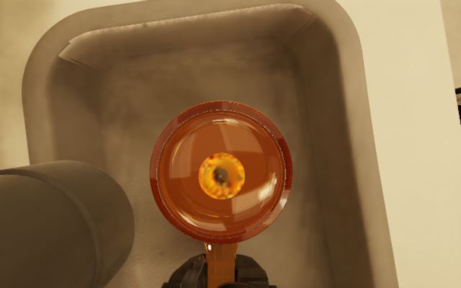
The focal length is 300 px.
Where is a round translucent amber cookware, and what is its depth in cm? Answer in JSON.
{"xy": [210, 182], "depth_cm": 15.8}
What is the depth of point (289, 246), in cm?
22.0
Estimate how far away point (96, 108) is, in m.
0.204
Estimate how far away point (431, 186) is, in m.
0.159
